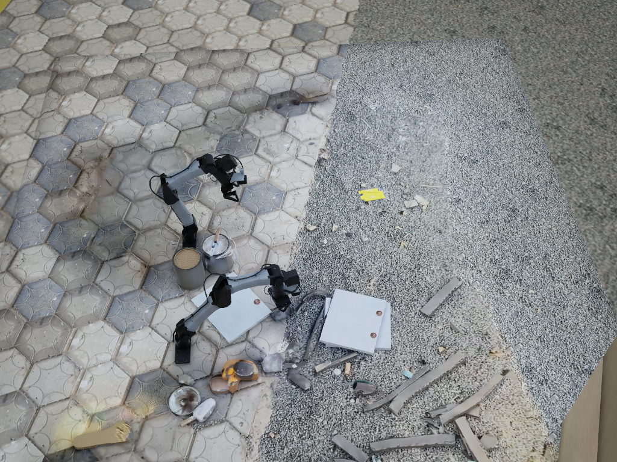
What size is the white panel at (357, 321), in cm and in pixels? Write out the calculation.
Actual span ≈ 25.5 cm
Opposite edges: (327, 314), (380, 327)
Span in the image = √((380 - 327)² + (327 - 314)²) = 55 px
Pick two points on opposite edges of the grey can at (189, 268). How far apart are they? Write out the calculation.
Actual span ≈ 13.6 cm
Opposite edges: (175, 272), (202, 265)
Span in the image = √((202 - 175)² + (272 - 265)²) = 28 px
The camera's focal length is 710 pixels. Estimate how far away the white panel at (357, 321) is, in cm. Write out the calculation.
Depth = focal length · actual span / span in the image = 710 · 25.5 / 55 = 329.2 cm
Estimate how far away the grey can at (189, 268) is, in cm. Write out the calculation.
Depth = focal length · actual span / span in the image = 710 · 13.6 / 28 = 344.9 cm
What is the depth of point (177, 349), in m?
3.24
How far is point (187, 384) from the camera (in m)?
3.14
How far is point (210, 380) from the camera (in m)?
3.12
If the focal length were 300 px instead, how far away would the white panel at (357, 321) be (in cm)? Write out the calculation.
Depth = focal length · actual span / span in the image = 300 · 25.5 / 55 = 139.1 cm
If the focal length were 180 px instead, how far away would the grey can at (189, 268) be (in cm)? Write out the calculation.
Depth = focal length · actual span / span in the image = 180 · 13.6 / 28 = 87.4 cm
